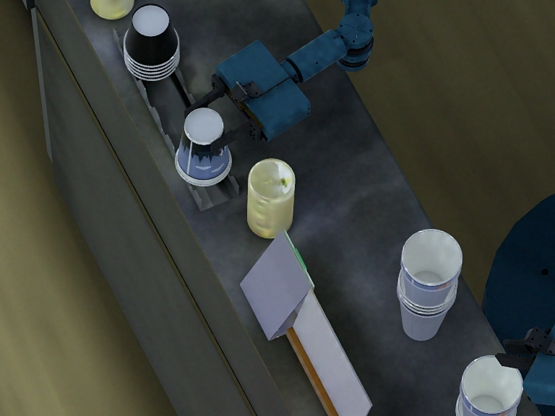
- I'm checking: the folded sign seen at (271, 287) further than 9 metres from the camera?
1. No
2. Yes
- 1.
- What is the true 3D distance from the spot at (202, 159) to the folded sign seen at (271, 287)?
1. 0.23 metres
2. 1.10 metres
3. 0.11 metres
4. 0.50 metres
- 1.
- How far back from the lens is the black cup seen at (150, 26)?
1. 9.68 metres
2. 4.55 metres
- 2.
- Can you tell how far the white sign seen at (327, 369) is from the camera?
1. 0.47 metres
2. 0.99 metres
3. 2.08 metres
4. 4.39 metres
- 4.
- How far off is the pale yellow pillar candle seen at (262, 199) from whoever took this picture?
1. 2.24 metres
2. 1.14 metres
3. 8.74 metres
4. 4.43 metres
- 4.
